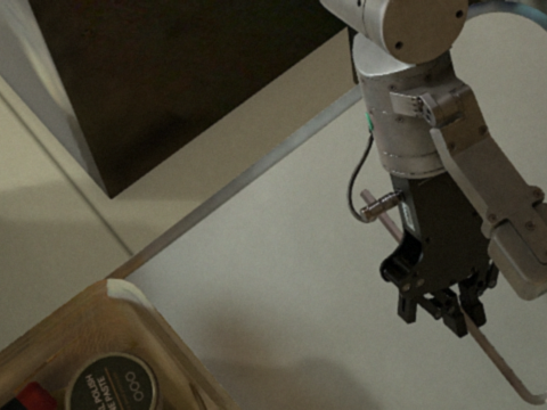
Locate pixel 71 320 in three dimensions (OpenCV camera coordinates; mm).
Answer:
(-138, 79, 1192)

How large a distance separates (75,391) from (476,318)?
276 mm

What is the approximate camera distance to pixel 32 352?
3.896 feet

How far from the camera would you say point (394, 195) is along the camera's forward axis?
1.090 m

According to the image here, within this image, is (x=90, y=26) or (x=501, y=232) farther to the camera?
(x=90, y=26)

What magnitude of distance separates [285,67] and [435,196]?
892mm

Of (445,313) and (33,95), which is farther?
(33,95)

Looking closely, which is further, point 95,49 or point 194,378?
point 95,49

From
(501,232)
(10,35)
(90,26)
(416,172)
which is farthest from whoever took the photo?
(10,35)

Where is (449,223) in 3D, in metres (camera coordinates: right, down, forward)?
(0.111, 0.012, 1.105)

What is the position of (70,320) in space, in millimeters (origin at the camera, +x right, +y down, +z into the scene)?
(-138, 79, 1191)

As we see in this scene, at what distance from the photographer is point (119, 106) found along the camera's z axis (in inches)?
70.63

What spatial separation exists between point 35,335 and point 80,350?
2.09 inches

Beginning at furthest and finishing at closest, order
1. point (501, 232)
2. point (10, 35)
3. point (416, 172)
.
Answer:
1. point (10, 35)
2. point (416, 172)
3. point (501, 232)

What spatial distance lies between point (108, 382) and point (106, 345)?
6.2cm

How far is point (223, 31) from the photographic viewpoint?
1824 millimetres

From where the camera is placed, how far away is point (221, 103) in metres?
1.927

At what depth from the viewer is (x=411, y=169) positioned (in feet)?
3.475

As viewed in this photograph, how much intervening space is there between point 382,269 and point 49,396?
24.7 cm

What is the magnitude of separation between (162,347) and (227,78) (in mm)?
742

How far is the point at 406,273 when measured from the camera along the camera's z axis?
3.689 ft

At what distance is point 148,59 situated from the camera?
176.8 cm

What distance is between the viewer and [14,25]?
171.3cm
